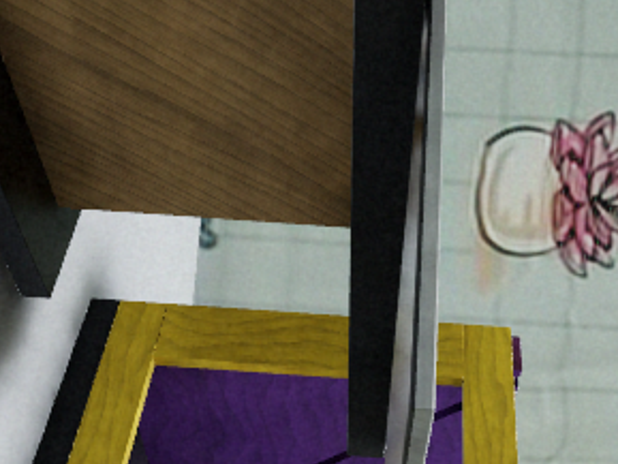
direct distance point (x=69, y=9)–the thin rectangular panel at pixel (x=409, y=441) ... 145 mm
closest between point (x=69, y=9) and point (x=170, y=388) ... point (x=69, y=9)
farthest of point (x=88, y=110) and the thin rectangular panel at pixel (x=409, y=441) ... point (x=88, y=110)
